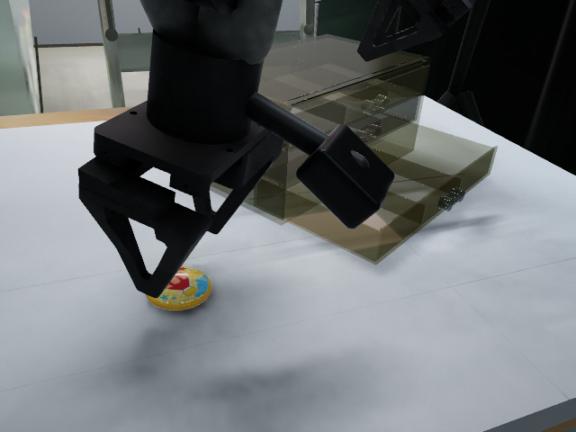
The real-world distance between point (274,21) and point (496,110) is approximately 182.8 cm.
A string stretched from point (255,81) to point (555,17) would measure 171.3 cm.
Seen from the camera, point (274,21) lies at a depth of 23.7 cm.
In this image, the depth of point (255,81) is roughly 26.7 cm.
Of the two, point (496,110) and point (146,290), the farther is point (496,110).
The distance from the camera to point (555,17) is 164.8 cm.
In this photo, of point (537,144) and point (203,4), the more distant one is point (537,144).
